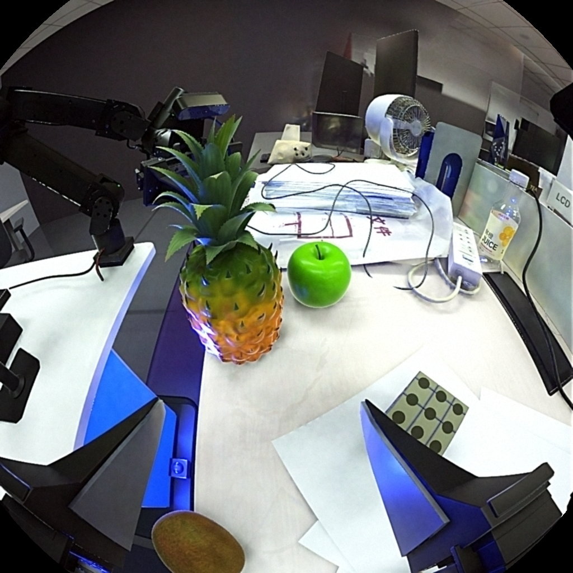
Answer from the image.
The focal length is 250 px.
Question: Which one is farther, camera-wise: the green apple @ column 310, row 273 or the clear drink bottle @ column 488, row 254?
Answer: the clear drink bottle

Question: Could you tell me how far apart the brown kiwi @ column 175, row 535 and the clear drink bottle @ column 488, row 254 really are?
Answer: 577 millimeters

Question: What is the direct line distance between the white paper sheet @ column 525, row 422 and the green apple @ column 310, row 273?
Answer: 330 millimeters

